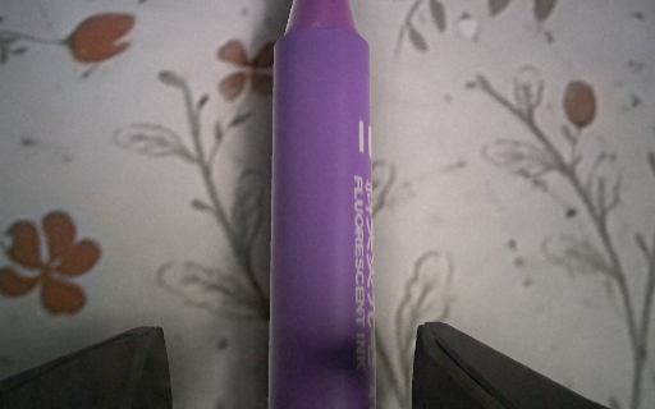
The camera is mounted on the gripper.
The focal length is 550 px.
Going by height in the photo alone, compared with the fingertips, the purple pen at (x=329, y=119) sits higher.
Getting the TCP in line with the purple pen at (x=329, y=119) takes 0.5cm right and 3.1cm up.
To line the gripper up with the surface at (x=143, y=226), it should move 2.5cm left and 1.2cm up.
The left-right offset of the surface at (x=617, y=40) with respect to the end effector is 5.4cm right.
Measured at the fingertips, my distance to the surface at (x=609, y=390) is 5.0cm.
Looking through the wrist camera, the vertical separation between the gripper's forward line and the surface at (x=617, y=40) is 4.0cm up.
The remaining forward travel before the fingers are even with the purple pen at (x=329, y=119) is 1.6cm.
